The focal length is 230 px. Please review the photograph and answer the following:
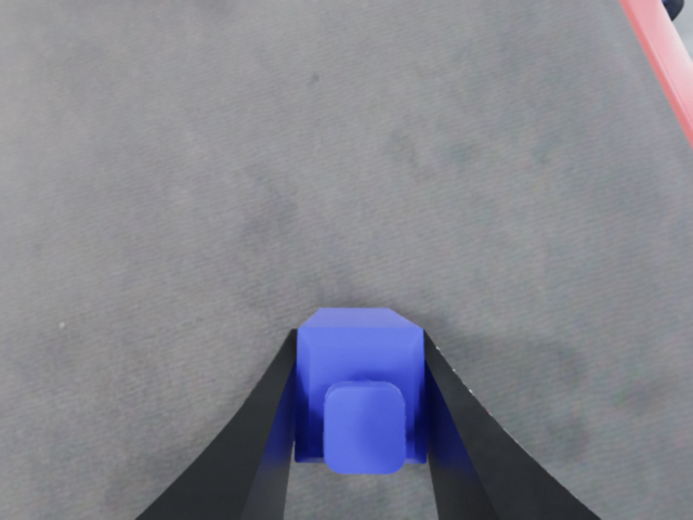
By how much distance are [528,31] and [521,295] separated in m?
0.199

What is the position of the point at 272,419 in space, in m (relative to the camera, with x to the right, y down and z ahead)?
(-0.020, 0.044, 0.065)

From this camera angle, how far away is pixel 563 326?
158mm

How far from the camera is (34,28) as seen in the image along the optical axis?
198 mm

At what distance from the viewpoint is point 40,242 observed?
0.593 ft

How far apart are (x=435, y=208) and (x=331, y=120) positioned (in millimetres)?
103

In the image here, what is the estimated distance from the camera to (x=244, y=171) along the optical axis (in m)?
0.178

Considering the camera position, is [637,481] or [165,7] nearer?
[637,481]

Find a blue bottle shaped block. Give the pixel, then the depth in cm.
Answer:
(358, 393), 6.3 cm

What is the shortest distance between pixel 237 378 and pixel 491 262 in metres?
0.195

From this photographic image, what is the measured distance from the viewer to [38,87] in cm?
19.3

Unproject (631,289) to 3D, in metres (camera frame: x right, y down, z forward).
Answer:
(0.192, 0.020, 0.159)

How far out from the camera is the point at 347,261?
6.65 inches

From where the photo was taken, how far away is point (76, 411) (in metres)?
0.168

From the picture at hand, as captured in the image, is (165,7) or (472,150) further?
(165,7)

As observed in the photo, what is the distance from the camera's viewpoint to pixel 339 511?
0.154 metres

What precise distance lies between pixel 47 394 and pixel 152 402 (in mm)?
79
